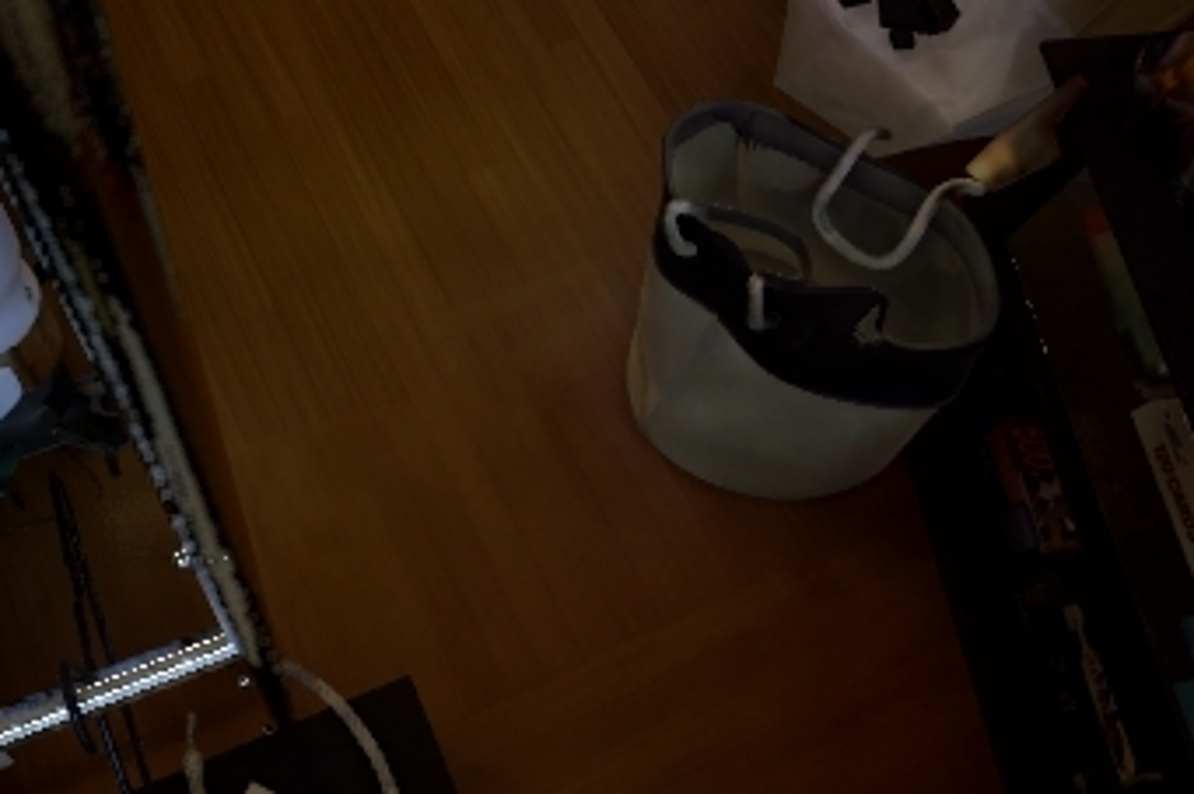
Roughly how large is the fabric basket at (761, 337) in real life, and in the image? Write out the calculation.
Actual size ≈ 38.0 cm
Edge pixels: (644, 281), (990, 335)
Size in the image = √((990 − 644)² + (335 − 281)²) = 350 px
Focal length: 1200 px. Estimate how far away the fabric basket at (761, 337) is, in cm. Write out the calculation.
Distance = focal length × actual size ÷ size in the image = 1200 × 38.0 ÷ 350 = 130.3 cm
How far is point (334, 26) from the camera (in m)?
1.893
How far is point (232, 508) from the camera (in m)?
0.409
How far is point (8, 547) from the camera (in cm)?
152.5
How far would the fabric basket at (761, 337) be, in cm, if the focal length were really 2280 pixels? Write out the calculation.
Distance = focal length × actual size ÷ size in the image = 2280 × 38.0 ÷ 350 = 247.5 cm
